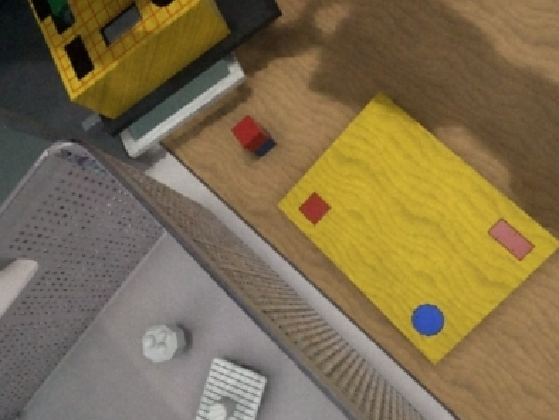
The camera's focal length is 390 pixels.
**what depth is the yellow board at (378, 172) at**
0.271 m

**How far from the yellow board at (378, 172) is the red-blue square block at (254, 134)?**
0.092 m

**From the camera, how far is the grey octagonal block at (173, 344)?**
0.290 m

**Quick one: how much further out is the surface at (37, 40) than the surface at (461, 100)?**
0.114 m

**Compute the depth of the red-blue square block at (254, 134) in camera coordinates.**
0.288 m

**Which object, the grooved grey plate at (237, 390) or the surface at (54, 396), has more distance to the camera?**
the surface at (54, 396)

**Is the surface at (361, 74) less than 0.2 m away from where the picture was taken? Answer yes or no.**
no

